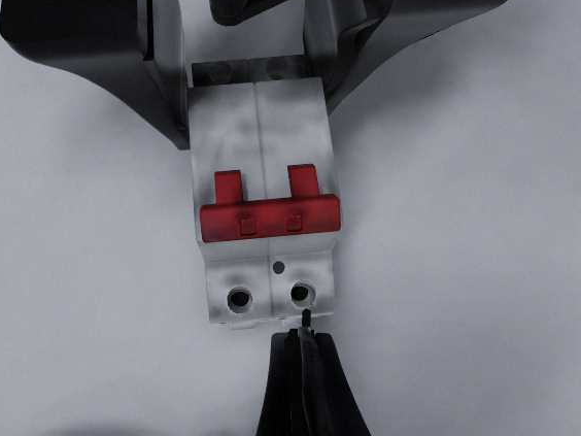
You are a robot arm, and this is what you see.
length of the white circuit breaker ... 7.6 centimeters
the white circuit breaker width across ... 3.4 centimeters
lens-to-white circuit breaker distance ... 13.1 centimeters
